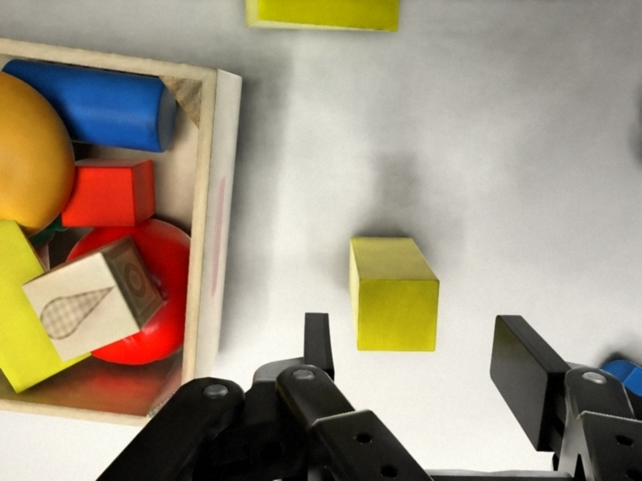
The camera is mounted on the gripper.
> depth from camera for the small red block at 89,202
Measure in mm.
211 millimeters
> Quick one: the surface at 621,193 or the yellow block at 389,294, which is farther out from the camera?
the surface at 621,193
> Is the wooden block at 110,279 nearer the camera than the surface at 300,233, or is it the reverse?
the wooden block at 110,279
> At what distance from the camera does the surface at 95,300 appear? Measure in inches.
7.0 inches
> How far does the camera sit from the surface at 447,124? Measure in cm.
23.8 centimeters
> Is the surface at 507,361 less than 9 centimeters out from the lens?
no
